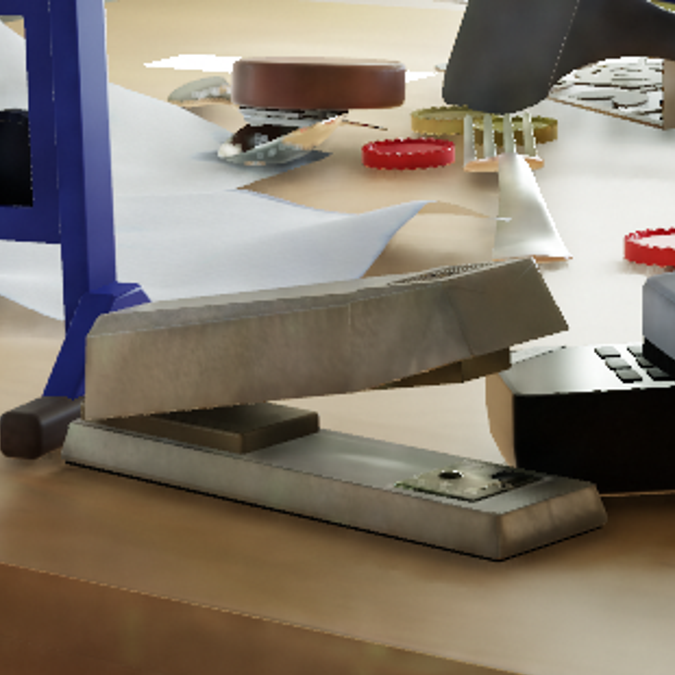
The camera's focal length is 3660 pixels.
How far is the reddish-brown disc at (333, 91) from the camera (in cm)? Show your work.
Actual size: about 6.3 cm
Opposite edges: (230, 91), (404, 91)
Size in pixels = 404 - 230 = 174 px
Distance = focal length * actual size / size in pixels = 3660 * 6.3 / 174 = 132.5 cm
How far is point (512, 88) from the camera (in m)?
1.319
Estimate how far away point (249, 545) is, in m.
0.829
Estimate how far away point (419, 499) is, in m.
0.818
